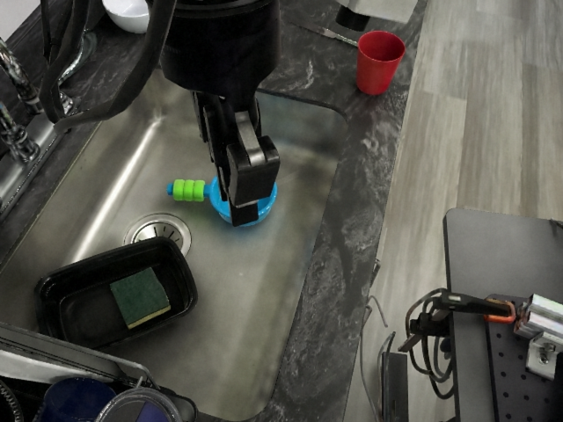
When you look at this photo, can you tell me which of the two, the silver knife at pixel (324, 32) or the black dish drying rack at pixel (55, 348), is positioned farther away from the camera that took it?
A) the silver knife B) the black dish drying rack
A)

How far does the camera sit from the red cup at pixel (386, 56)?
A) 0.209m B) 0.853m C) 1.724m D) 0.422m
B)

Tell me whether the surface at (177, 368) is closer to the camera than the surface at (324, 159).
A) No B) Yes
B)

